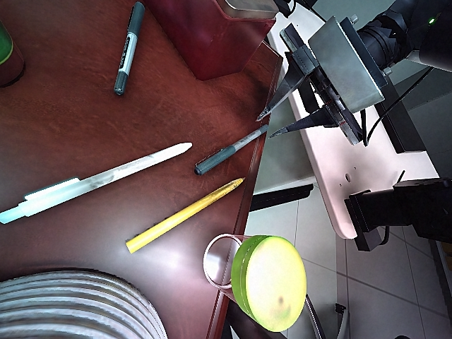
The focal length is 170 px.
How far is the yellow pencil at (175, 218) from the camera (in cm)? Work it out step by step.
Actual size: about 12.4 cm
Edges: (128, 248), (241, 177)
Size in pixels = sqrt((241 - 128)^2 + (248 - 177)^2) = 133 px
Depth = focal length * actual size / size in pixels = 170 * 12.4 / 133 = 15.8 cm
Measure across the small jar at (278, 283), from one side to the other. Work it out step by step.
Actual size: about 5.0 cm
Edges: (231, 283), (306, 283)
Size in pixels = 306 - 231 = 75 px
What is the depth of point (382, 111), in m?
0.556
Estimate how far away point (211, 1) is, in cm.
15.5
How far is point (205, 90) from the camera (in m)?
0.222
